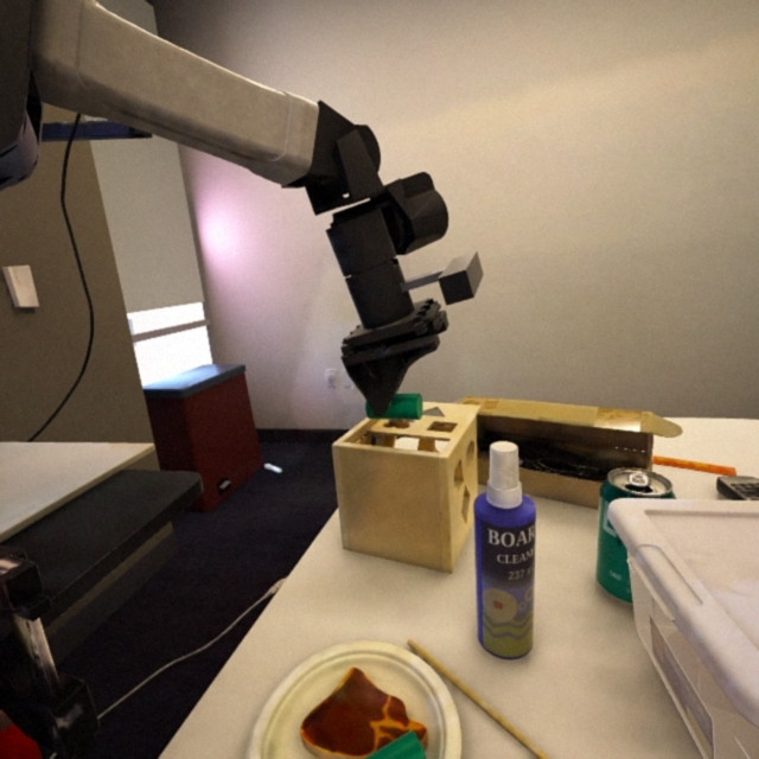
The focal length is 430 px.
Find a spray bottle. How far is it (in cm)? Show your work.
Location: (504, 540)
Opposite edges: (475, 575), (534, 575)
Size in pixels = 534 - 475 = 59 px
True size ≈ 4.8 cm
Distance = focal length * true size / size in pixels = 430 * 4.8 / 59 = 35.0 cm
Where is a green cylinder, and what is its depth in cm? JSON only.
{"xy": [404, 409], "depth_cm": 47.5}
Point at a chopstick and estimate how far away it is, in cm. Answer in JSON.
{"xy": [471, 696], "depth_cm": 34.1}
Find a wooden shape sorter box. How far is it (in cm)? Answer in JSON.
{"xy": [382, 520], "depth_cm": 50.3}
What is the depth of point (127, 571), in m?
1.555
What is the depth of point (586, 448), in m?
0.688
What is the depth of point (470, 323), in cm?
239.6
